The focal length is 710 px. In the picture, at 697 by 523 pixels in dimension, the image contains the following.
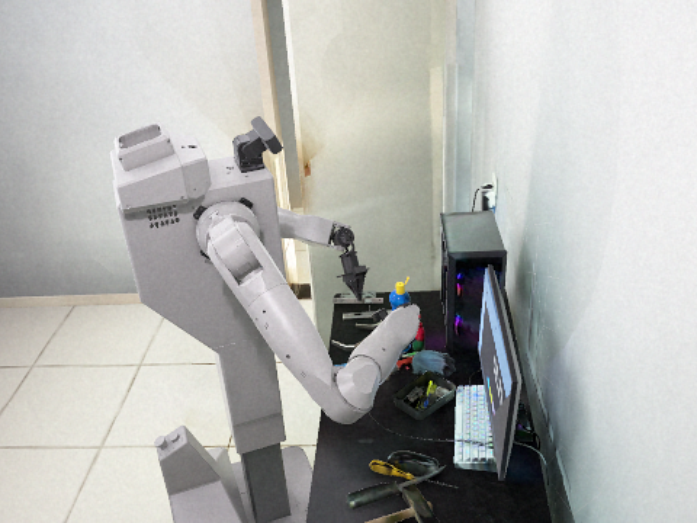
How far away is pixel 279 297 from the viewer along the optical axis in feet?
5.288

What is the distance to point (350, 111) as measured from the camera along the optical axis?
303.8 cm

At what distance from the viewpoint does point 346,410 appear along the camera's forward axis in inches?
61.94

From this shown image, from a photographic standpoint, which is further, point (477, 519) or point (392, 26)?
point (392, 26)

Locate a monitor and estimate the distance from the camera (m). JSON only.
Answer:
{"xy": [492, 333], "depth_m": 1.827}

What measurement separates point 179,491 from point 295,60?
1625 millimetres

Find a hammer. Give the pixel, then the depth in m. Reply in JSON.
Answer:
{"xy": [418, 510], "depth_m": 1.703}

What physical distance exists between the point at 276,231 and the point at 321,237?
547mm

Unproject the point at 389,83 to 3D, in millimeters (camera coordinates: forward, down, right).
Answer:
(3130, -779, 181)

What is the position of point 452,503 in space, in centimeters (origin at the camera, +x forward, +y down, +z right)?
(175.7, 59.4, 25.5)

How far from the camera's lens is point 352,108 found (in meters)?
3.038

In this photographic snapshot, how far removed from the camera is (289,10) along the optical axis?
8.768ft

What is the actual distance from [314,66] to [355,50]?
21.6 centimetres

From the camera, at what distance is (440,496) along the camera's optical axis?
177.8 cm

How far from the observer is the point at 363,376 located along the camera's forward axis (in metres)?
1.615

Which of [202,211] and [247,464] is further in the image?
[247,464]

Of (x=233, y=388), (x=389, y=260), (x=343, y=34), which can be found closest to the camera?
(x=233, y=388)

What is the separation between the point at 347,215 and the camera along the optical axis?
3.242m

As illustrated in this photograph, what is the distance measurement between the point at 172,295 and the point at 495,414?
87.3 cm

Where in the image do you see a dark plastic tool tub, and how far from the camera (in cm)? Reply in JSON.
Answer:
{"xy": [423, 379], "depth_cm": 213.4}
